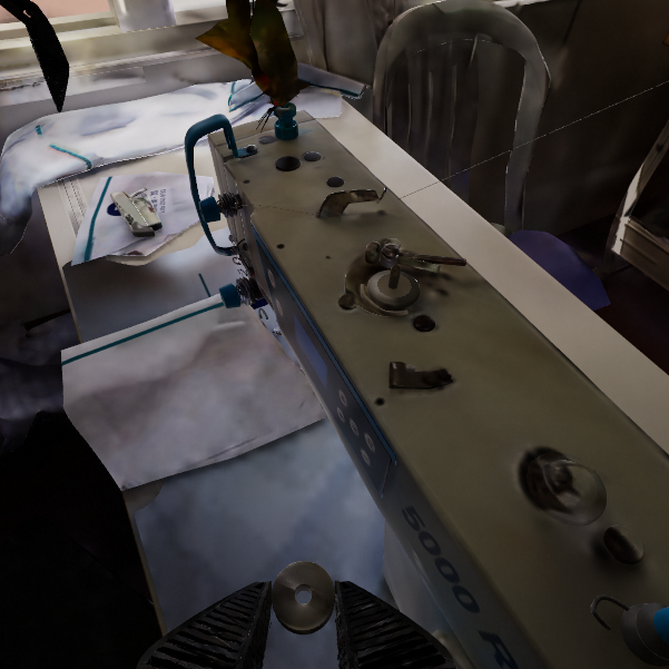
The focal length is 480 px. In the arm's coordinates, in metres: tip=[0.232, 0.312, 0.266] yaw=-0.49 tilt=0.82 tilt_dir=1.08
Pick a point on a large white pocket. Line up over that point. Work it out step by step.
Large white pocket: pixel (234, 397)
Going straight down, the gripper lands at: (309, 659)
Gap right in the image ~ -0.078 m
Gap up in the image ~ 0.218 m
Image right, in the arm's axes = (cos(yaw), sin(yaw)) = (cos(-0.49), sin(-0.49)) = (0.882, -0.471)
Image up, in the arm's axes = (-sin(yaw), cos(yaw)) = (0.471, 0.882)
Move = gap right * image right + gap up * image up = -0.078 * (0.882, -0.471) + 0.218 * (0.471, 0.882) = (0.034, 0.229) m
New position = tip + move = (0.232, 0.312) + (0.034, 0.229) = (0.266, 0.541) m
Length of the move = sqrt(0.034**2 + 0.229**2) = 0.232 m
Lined up before the move (within 0.02 m)? 0.232 >= 0.02, so no
